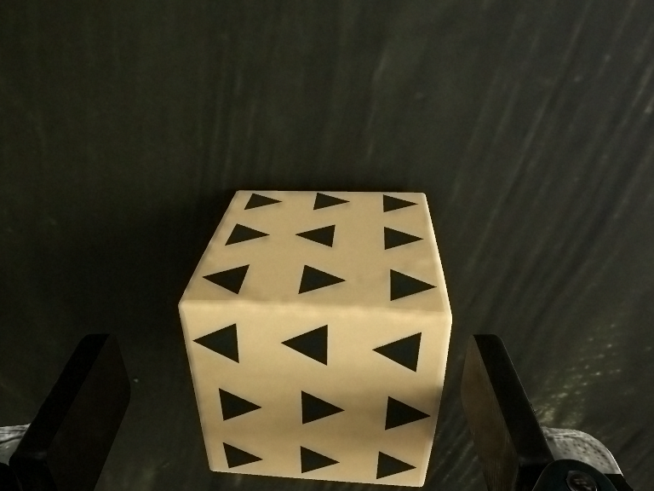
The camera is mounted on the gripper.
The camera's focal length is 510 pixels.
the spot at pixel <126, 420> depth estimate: 20.4 centimeters
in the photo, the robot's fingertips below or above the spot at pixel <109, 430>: Above
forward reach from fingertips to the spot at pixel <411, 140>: 3.2 centimeters
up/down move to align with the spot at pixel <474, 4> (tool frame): 7.9 centimeters up
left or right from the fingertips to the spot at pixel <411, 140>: Right
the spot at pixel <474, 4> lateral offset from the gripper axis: 4.6 centimeters to the right
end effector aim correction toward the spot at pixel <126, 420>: 7.3 centimeters to the left, then 7.3 centimeters down
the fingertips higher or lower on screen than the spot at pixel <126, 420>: Higher
